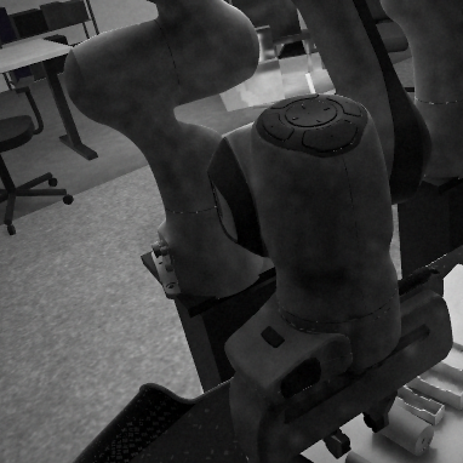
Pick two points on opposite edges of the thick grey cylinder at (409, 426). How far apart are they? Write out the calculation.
True size ≈ 3.3 cm
Opposite edges: (399, 444), (416, 415)
Apparent size = √((416 - 399)² + (444 - 415)²) = 34 px
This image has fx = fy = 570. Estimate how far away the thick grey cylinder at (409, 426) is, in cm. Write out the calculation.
Depth = focal length × true size / apparent size = 570 × 3.3 / 34 = 55.3 cm
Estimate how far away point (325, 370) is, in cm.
39.0
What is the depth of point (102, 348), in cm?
210.8
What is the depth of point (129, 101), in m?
0.69
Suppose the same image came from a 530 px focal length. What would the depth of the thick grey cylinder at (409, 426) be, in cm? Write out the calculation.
Depth = focal length × true size / apparent size = 530 × 3.3 / 34 = 51.4 cm
